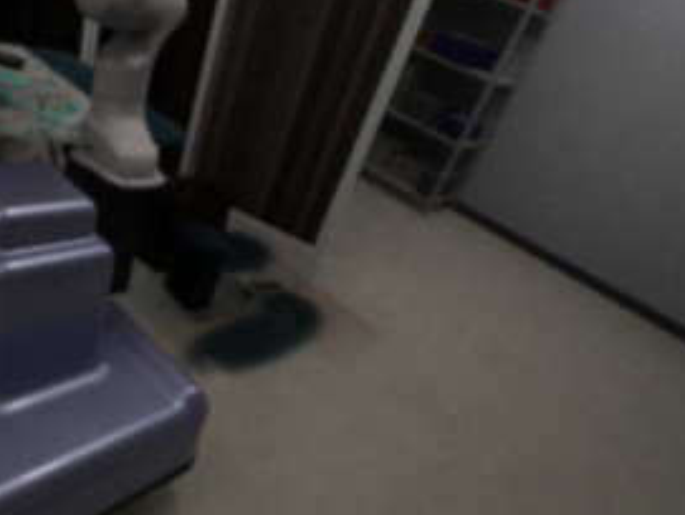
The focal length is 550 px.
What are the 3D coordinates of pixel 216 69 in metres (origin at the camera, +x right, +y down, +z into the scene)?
(-0.587, -0.796, 2.437)

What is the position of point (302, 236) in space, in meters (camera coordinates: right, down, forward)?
(-0.226, -0.078, 2.563)

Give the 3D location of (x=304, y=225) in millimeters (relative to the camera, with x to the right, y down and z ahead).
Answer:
(-213, -123, 2544)

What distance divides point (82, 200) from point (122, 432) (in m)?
0.464

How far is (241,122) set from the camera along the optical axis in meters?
2.478

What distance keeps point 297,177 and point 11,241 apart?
5.473ft

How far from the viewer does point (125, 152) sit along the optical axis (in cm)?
112.2

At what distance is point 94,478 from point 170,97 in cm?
184.9

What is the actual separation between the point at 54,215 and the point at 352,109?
5.160ft

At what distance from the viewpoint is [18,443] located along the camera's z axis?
2.975 feet

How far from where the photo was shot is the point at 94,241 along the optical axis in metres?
1.017

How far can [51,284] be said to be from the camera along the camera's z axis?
933 mm

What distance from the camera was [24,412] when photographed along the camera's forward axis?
0.966 m

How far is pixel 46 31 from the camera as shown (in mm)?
2016

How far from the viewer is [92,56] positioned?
2.106 meters

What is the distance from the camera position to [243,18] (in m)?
2.338
